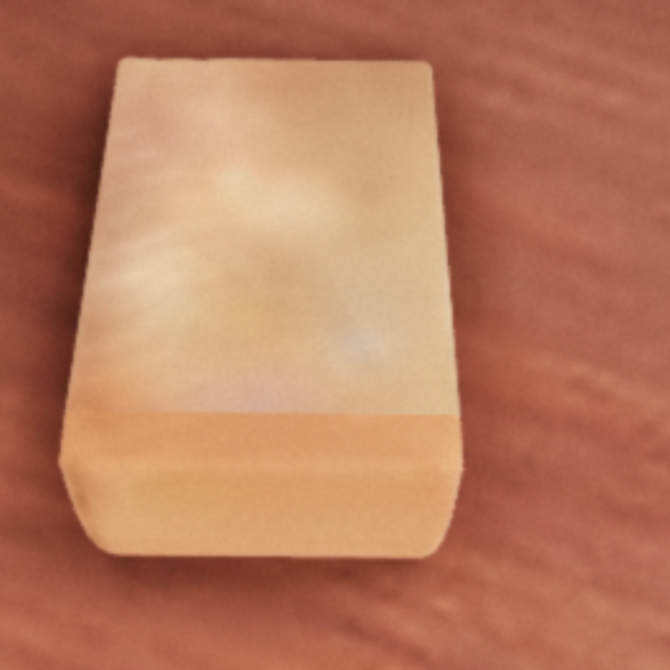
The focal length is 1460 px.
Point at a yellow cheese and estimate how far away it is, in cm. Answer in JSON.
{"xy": [228, 340], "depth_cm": 14.6}
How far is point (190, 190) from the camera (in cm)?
15.8
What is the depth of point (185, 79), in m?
0.169
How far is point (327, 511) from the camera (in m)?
0.144
